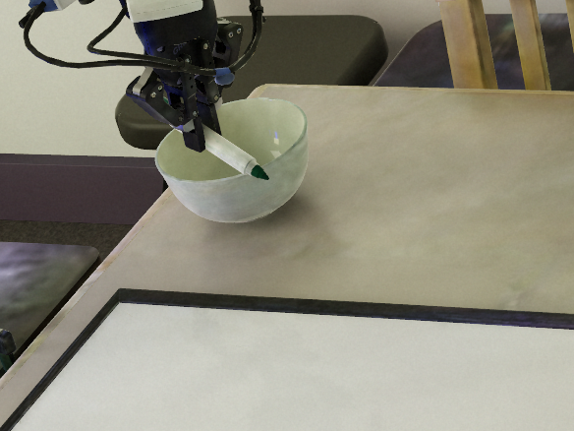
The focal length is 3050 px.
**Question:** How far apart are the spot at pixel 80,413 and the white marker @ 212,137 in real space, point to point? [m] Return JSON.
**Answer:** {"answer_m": 0.3}

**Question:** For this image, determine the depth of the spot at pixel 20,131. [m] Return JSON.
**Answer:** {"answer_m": 4.6}

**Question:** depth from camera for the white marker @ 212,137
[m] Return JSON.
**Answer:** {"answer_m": 2.8}

